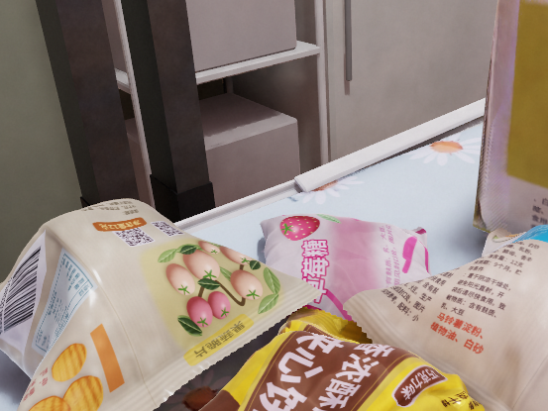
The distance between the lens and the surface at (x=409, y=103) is 149.5 centimeters.
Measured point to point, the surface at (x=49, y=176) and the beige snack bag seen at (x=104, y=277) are 135.6 centimeters apart.
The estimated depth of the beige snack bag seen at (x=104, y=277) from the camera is 19.3 centimeters.
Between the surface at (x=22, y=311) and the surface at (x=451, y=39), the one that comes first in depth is the surface at (x=22, y=311).
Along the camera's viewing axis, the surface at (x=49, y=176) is 145.8 centimeters out.
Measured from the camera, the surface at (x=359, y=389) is 16.7 centimeters away.
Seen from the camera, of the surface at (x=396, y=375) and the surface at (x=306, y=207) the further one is the surface at (x=306, y=207).
